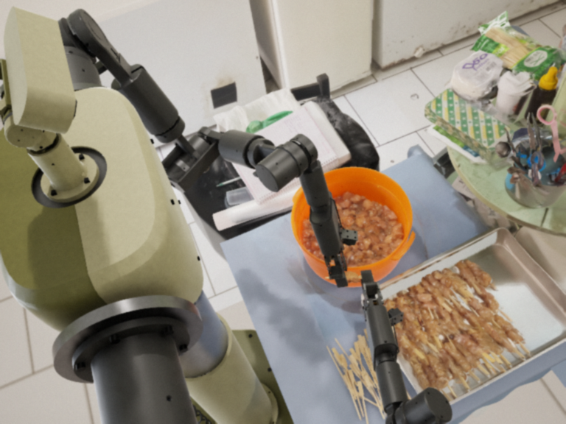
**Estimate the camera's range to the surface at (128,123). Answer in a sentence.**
It's 67 cm away.

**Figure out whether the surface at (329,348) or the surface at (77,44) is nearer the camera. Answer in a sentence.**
The surface at (77,44) is closest.

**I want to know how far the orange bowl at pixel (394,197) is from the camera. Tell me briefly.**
Roughly 140 cm from the viewpoint.

